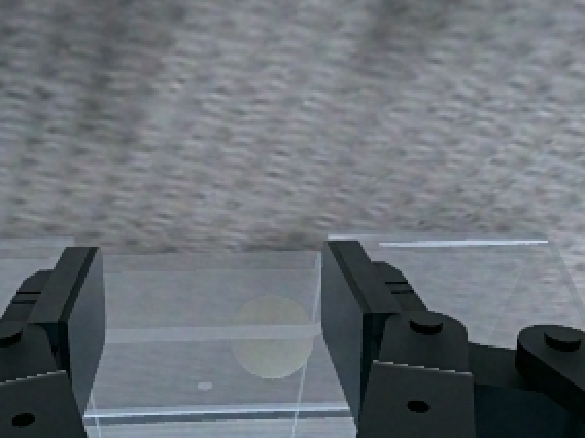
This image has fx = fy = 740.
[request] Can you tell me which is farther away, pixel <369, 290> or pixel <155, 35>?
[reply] pixel <155, 35>
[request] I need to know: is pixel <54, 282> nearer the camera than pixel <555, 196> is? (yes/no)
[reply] yes
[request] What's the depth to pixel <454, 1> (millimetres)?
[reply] about 166 mm
